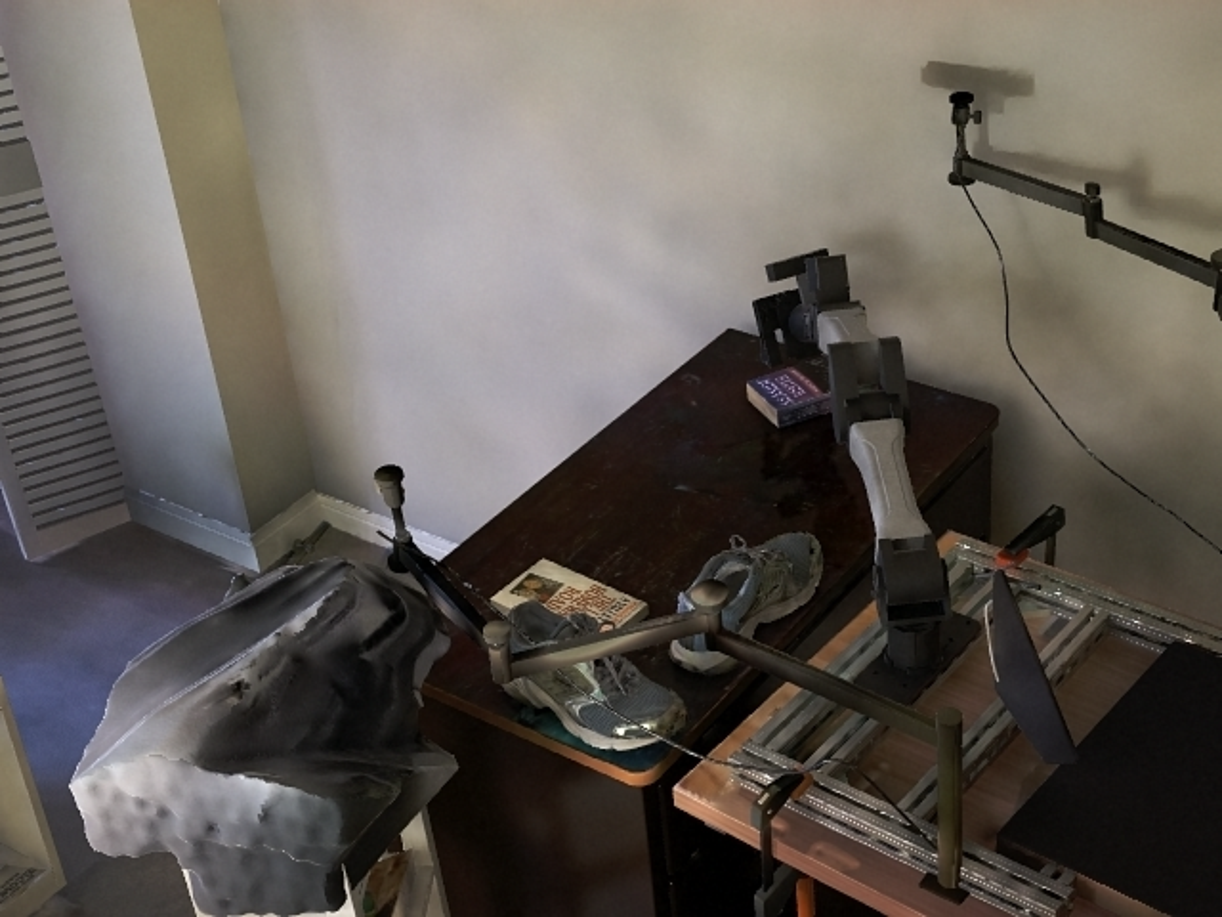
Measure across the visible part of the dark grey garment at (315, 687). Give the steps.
True size: about 40.7 cm
Endpoints: (175, 856), (408, 578)
Size in the image = sqrt((408 - 175)^2 + (856 - 578)^2) = 363 px
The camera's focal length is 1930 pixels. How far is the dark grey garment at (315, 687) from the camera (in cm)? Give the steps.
Distance from the camera = focal length * true size / size in the image = 1930 * 40.7 / 363 = 216.4 cm
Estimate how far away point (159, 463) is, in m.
3.96
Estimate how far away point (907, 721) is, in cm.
190.8
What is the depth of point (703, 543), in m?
2.57
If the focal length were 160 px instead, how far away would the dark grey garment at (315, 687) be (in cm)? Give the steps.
Distance from the camera = focal length * true size / size in the image = 160 * 40.7 / 363 = 17.9 cm
